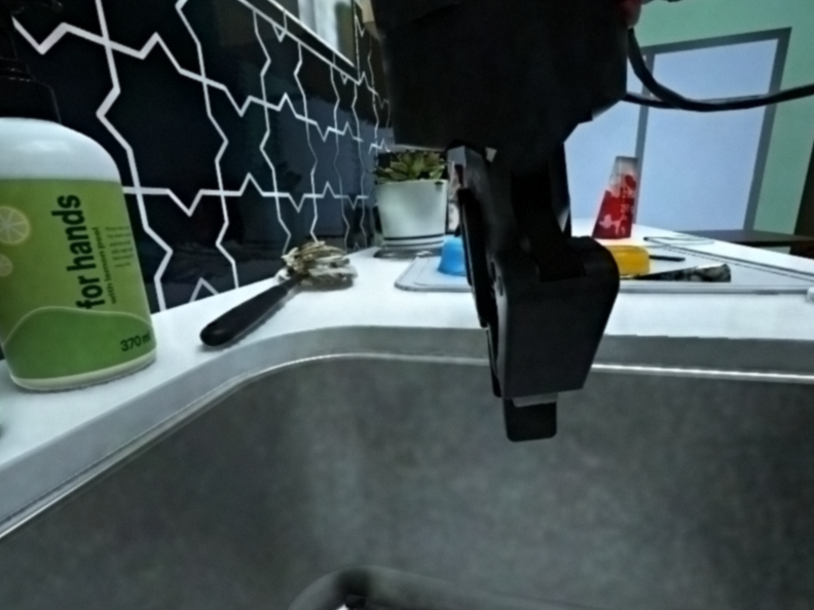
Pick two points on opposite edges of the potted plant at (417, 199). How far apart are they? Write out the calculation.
Actual size: about 11.4 cm
Edges: (376, 199), (446, 199)
Apparent size = 446 - 376 = 70 px
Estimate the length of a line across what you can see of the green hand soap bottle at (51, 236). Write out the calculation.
Actual size: about 12.5 cm
Edges: (12, 117), (100, 381)
Apparent size = sqrt((100 - 12)^2 + (381 - 117)^2) = 278 px
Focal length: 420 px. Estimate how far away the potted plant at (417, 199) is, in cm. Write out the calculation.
Depth = focal length * actual size / apparent size = 420 * 11.4 / 70 = 68.4 cm
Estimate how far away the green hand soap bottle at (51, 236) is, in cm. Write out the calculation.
Depth = focal length * actual size / apparent size = 420 * 12.5 / 278 = 18.9 cm
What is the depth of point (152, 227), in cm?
36.5
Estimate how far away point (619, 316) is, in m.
0.29
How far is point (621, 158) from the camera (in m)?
0.78
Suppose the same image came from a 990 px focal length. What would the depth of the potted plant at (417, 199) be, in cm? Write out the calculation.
Depth = focal length * actual size / apparent size = 990 * 11.4 / 70 = 161.2 cm
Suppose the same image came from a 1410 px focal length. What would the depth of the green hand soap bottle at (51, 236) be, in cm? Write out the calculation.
Depth = focal length * actual size / apparent size = 1410 * 12.5 / 278 = 63.4 cm
